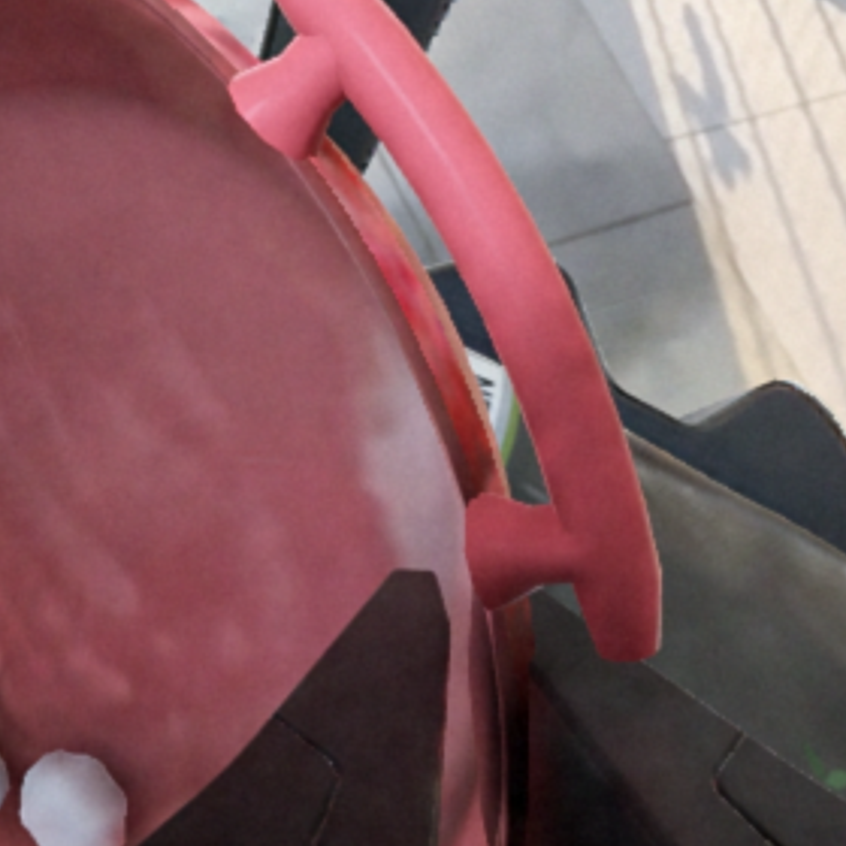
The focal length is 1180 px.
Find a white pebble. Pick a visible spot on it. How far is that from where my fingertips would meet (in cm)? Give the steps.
Where the fingertips would meet: pixel (442, 626), depth ~ 10.8 cm
White pebble: pixel (71, 799), depth ~ 14.7 cm
Ahead = object depth - fingertip depth = 14.7 - 10.8 = 3.9 cm
Right of the fingertips ~ -4.2 cm
Down from the fingertips ~ 3.2 cm
Straight-line distance = sqrt(ahead**2 + right**2 + down**2) = sqrt(3.9**2 + (-4.2)**2 + 3.2**2) = 6.6 cm
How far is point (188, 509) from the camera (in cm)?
14.4
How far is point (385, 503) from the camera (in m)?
0.131
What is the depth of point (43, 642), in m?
0.159
